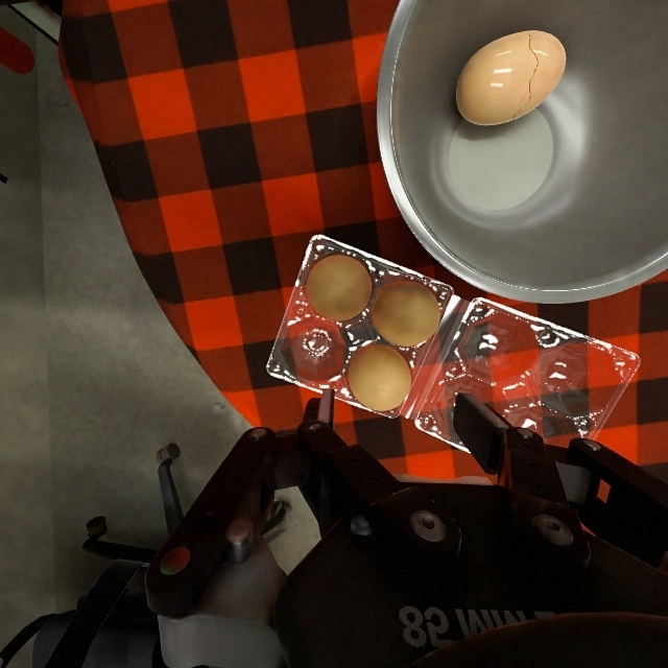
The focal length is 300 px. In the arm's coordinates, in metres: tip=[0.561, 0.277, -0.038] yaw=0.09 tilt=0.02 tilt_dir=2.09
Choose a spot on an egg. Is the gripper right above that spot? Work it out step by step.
Egg: at (387, 383)
Going straight down, the gripper lands at: (385, 389)
Offset right in the image ≈ 0.001 m
Offset up in the image ≈ 0.004 m
Image right, in the arm's axes = (cos(yaw), sin(yaw)) = (cos(0.09), sin(0.09)) = (0.996, 0.090)
Image up, in the arm's axes = (-sin(yaw), cos(yaw)) = (-0.090, 0.996)
Move = offset right × image right + offset up × image up = 0.001 × (0.996, 0.090) + 0.004 × (-0.090, 0.996) = (0.001, 0.004) m
New position = tip + move = (0.561, 0.277) + (0.001, 0.004) = (0.562, 0.281) m
Distance to move = √(0.001² + 0.004²) = 0.004 m
Lined up (within 0.02 m)? 0.004 < 0.02, so yes
